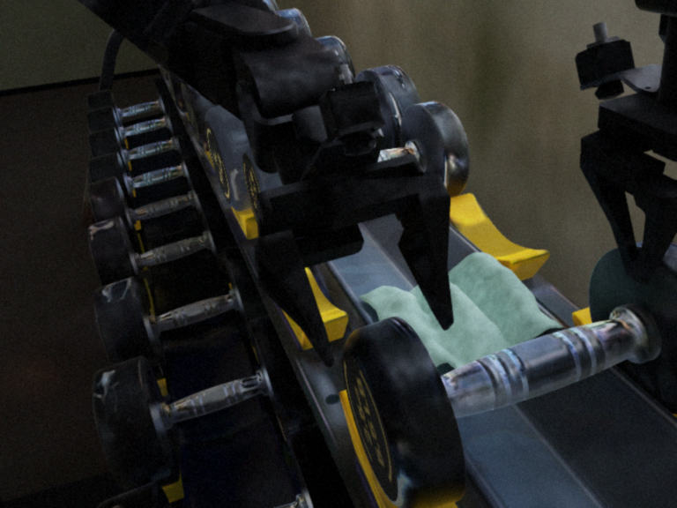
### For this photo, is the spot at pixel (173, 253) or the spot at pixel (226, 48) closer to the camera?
The spot at pixel (226, 48)

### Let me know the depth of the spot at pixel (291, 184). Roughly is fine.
37 centimeters

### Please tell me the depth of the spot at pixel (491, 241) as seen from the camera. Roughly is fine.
64 centimeters

